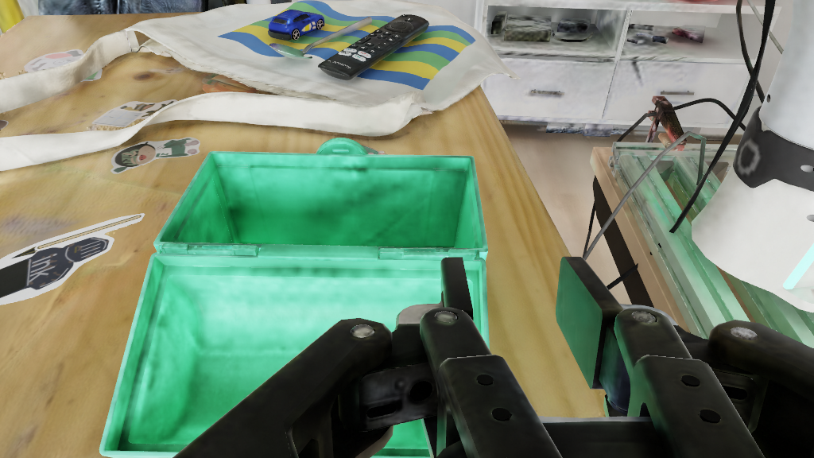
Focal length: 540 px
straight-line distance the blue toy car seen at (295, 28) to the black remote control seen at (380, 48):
10.9 cm
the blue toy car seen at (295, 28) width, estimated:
3.5 cm
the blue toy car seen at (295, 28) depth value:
56.2 cm
